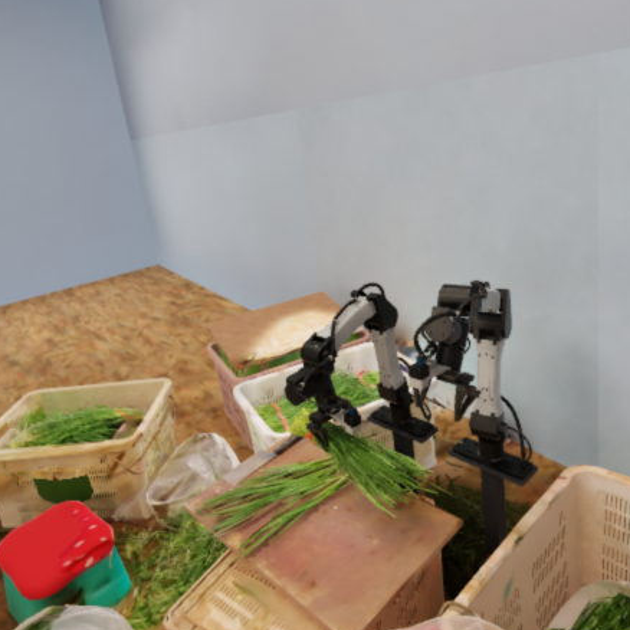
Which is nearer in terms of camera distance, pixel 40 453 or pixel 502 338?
pixel 502 338

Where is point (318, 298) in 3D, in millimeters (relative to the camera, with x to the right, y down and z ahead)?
(14, -75, 2677)

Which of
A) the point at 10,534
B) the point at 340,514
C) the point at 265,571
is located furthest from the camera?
the point at 10,534

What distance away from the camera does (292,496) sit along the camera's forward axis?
1438mm

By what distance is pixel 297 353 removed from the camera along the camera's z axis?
232.0cm

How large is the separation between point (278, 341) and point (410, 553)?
124.6 cm

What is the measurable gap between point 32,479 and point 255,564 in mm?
1147

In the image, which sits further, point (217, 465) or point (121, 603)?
point (217, 465)

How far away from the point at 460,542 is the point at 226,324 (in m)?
1.344

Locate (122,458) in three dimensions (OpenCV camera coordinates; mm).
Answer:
(-683, 511, 1913)

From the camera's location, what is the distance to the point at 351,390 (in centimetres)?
204.0

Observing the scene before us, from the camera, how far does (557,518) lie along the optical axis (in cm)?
137.1

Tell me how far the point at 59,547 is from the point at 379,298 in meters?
1.168

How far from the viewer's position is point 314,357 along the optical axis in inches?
53.10

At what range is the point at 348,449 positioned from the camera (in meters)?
1.368

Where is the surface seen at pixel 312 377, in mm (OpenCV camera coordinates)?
(-8, 161, 1366)

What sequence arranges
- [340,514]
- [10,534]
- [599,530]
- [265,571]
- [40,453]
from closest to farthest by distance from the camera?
[265,571]
[340,514]
[599,530]
[10,534]
[40,453]

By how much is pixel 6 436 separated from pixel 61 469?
0.389 m

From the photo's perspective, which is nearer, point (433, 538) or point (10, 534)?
point (433, 538)

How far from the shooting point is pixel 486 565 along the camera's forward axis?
1.199m

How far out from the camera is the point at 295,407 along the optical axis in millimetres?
2055

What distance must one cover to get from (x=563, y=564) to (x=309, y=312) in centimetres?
144.4

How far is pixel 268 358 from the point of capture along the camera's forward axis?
2256 mm
